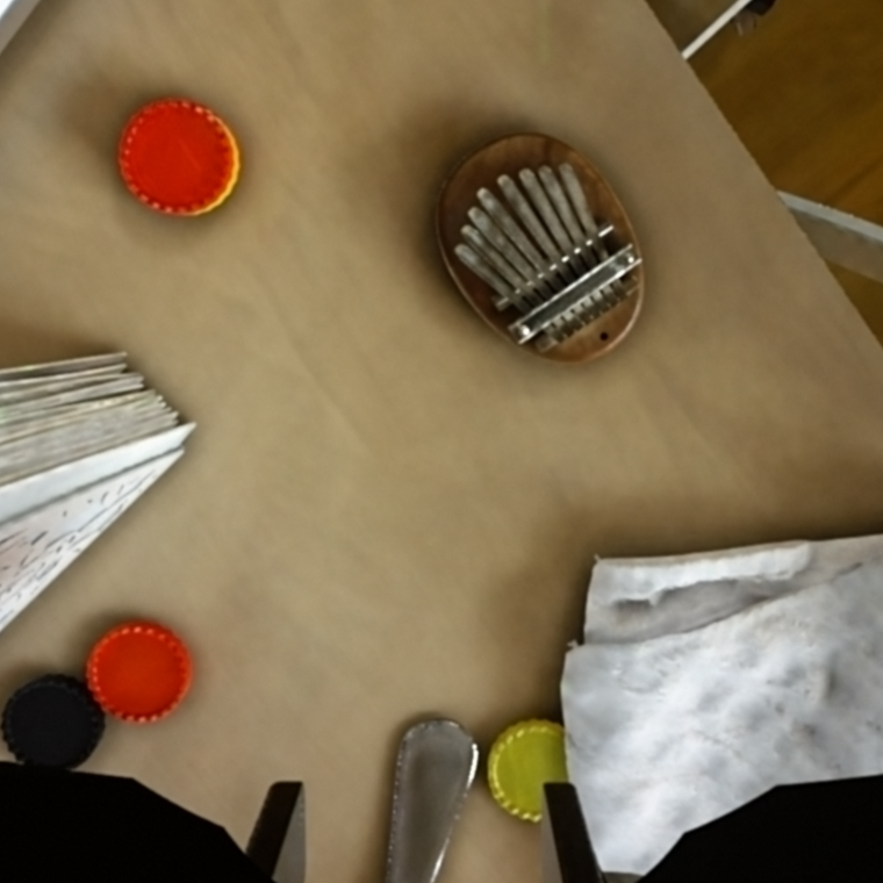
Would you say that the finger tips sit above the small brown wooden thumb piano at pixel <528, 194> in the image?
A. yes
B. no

B. no

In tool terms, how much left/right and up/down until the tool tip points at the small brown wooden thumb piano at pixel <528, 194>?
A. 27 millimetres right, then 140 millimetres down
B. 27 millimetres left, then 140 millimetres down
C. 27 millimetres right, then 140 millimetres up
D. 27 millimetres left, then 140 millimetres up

C. 27 millimetres right, then 140 millimetres up

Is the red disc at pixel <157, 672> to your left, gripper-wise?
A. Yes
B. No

A. Yes

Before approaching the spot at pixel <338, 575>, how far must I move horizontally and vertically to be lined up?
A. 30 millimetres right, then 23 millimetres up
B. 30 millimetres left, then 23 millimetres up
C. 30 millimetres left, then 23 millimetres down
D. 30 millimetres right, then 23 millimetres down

B. 30 millimetres left, then 23 millimetres up

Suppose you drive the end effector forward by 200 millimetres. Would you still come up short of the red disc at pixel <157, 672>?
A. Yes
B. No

B. No

